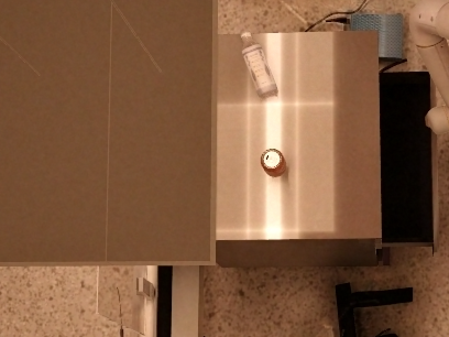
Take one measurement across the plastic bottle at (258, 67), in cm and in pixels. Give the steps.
Physical size: about 19.1 cm
Endpoints: (246, 35), (269, 96)
Size in the image = sqrt((269 - 246)^2 + (96 - 35)^2) = 65 px
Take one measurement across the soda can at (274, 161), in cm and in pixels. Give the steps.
Physical size: about 6.5 cm
Endpoints: (263, 168), (283, 157)
Size in the image = sqrt((283 - 263)^2 + (168 - 157)^2) = 23 px
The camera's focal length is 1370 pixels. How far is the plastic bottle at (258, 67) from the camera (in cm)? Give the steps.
Distance = focal length * physical size / size in the image = 1370 * 19.1 / 65 = 402.6 cm
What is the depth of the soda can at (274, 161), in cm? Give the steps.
Distance = focal length * physical size / size in the image = 1370 * 6.5 / 23 = 387.2 cm
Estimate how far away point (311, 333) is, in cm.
468.5
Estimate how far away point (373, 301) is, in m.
4.63
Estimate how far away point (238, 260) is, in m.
4.47
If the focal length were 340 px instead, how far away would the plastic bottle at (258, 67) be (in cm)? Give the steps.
Distance = focal length * physical size / size in the image = 340 * 19.1 / 65 = 99.9 cm
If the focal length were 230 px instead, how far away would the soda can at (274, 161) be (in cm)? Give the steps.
Distance = focal length * physical size / size in the image = 230 * 6.5 / 23 = 65.0 cm
